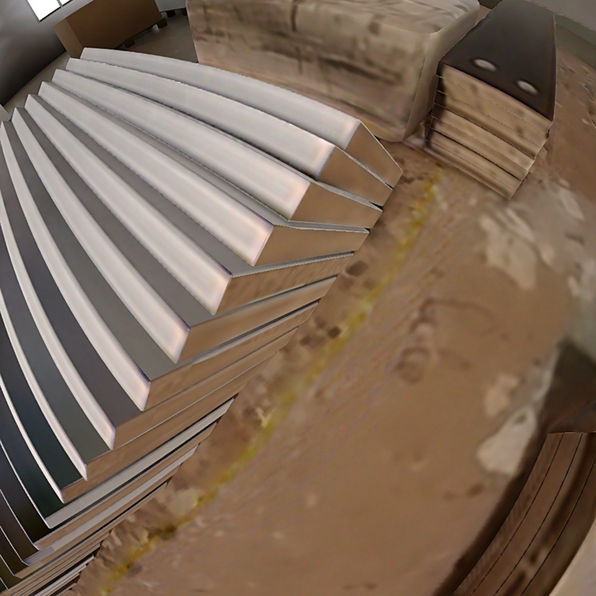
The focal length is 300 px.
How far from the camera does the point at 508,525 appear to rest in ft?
0.367

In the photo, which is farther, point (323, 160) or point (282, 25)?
point (282, 25)

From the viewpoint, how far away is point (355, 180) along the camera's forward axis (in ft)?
0.405

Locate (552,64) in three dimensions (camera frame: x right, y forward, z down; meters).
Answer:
(0.218, 0.139, -0.201)

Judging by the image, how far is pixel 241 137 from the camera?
0.104 metres

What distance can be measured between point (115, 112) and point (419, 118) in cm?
22.6

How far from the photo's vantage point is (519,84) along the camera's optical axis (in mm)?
125

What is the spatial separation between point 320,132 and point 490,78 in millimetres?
133

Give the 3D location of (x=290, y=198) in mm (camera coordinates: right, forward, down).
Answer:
(-2, 88, -30)

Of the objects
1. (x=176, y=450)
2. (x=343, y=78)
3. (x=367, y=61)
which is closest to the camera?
(x=176, y=450)

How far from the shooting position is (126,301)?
84 mm

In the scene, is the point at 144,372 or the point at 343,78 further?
the point at 343,78

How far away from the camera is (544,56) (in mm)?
143

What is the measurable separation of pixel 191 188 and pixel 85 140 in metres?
0.084

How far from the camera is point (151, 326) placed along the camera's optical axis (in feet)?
0.262

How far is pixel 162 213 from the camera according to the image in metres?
0.085

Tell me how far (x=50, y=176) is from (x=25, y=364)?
90mm
